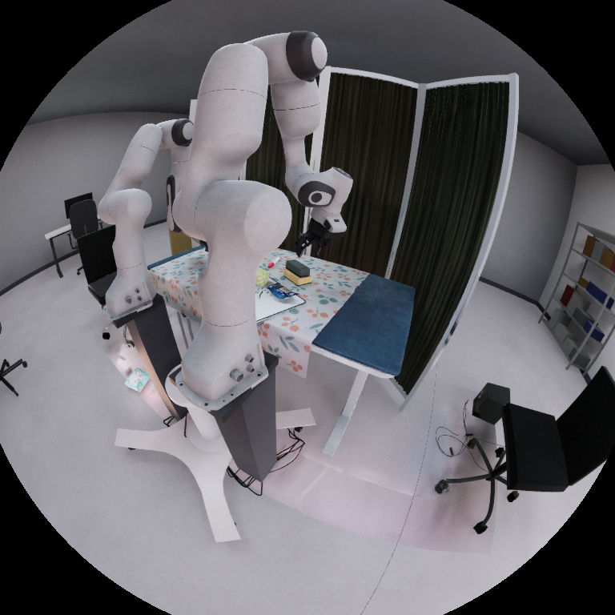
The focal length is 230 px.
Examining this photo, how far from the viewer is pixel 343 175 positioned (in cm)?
57.9

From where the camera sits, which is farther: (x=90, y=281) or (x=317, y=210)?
(x=90, y=281)

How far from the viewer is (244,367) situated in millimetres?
451

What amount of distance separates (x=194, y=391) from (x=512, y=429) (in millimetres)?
1199

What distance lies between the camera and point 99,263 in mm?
1350

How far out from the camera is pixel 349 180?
23.37 inches

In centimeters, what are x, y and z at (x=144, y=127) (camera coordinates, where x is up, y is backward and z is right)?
(56.9, -44.3, -51.6)

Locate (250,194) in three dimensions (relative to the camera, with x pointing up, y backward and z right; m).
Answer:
(0.142, -0.260, -0.072)

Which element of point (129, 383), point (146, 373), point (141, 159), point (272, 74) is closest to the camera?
point (272, 74)

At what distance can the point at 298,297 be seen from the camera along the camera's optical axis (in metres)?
0.815

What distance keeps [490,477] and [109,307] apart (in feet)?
6.056

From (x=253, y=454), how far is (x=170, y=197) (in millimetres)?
1004

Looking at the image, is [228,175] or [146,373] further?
[146,373]

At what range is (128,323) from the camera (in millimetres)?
698

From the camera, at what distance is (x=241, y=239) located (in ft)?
0.915

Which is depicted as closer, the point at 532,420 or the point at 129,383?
the point at 532,420

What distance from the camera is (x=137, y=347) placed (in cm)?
77.3

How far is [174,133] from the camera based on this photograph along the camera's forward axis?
1.721 feet

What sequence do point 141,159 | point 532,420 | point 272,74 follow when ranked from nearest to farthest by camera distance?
point 272,74 < point 141,159 < point 532,420

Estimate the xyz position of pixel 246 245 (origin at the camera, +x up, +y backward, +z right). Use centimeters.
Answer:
(8.0, -28.5, -7.9)

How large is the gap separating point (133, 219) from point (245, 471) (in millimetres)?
1091

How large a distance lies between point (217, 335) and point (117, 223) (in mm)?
490

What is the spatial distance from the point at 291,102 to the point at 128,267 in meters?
0.658
